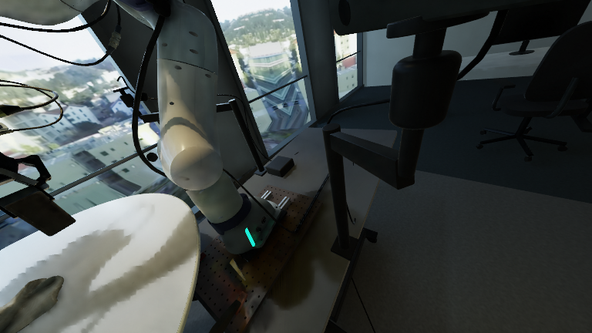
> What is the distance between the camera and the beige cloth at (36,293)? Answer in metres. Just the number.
0.390
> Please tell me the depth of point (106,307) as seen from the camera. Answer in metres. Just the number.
0.331
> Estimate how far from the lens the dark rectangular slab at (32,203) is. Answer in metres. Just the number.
0.367
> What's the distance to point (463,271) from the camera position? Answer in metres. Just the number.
1.121
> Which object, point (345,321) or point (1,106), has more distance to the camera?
point (345,321)
